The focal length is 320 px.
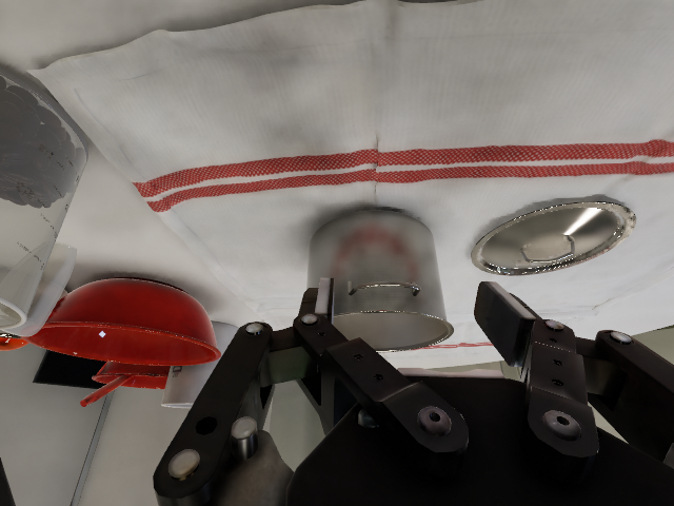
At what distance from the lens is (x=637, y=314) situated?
38.0 centimetres

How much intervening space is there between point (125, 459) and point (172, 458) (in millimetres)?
1388

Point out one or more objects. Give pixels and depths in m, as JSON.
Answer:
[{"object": "red bowl", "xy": [115, 309], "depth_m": 0.252}, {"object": "red spoon", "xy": [104, 391], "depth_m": 0.404}]

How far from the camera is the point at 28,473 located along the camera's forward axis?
2.935 feet

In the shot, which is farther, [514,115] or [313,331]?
[514,115]

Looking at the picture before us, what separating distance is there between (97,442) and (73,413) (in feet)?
0.391

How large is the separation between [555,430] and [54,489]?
1371 mm

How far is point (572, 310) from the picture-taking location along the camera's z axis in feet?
1.151

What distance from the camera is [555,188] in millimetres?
182

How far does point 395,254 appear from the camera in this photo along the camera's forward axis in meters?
0.184

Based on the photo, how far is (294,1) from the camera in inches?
4.21

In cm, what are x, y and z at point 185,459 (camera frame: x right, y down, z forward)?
(-3.0, 4.1, 6.4)

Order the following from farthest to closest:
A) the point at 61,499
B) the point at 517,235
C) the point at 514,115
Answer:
the point at 61,499, the point at 517,235, the point at 514,115

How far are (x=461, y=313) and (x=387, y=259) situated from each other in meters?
0.226

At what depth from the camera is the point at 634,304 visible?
1.146 feet

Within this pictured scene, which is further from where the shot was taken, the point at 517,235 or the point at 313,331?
the point at 517,235

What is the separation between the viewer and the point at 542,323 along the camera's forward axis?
0.116 meters

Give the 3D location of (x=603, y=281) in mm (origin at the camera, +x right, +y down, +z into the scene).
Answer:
(245, 27, 297)
